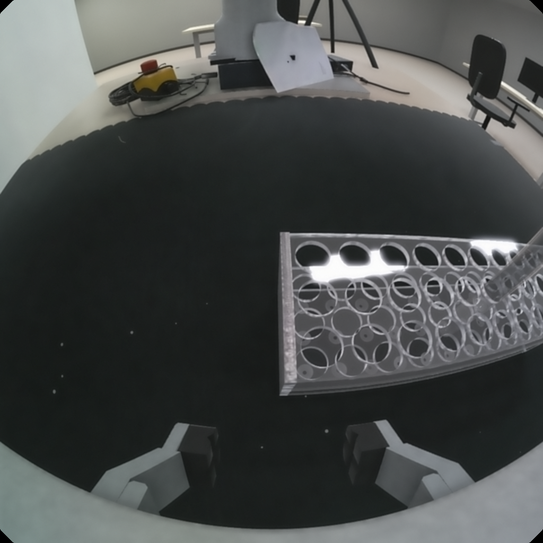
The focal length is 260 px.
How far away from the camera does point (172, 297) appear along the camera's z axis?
0.668 feet

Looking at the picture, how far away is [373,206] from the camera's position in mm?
260

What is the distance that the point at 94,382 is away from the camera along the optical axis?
0.161 metres

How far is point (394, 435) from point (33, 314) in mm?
320

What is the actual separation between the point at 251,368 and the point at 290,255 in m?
0.090

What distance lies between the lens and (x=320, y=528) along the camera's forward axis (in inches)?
1.21

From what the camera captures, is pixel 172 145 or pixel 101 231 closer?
pixel 101 231

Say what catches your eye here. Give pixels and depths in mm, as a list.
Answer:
- clear test tube rack (336, 344): 144 mm

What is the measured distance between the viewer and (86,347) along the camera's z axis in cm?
17.7

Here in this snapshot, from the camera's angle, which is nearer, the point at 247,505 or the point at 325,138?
the point at 247,505

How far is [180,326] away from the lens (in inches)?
7.48

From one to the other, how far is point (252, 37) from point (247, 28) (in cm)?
2.3

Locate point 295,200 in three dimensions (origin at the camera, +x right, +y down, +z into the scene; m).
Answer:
(0.025, -0.075, 0.263)

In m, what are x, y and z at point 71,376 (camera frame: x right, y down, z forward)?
(-0.171, 0.090, 0.161)

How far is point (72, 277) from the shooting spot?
0.214 m

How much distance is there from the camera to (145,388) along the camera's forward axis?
0.162 meters

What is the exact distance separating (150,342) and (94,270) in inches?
4.25

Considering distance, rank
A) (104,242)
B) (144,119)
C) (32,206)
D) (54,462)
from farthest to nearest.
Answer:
(144,119) → (32,206) → (104,242) → (54,462)
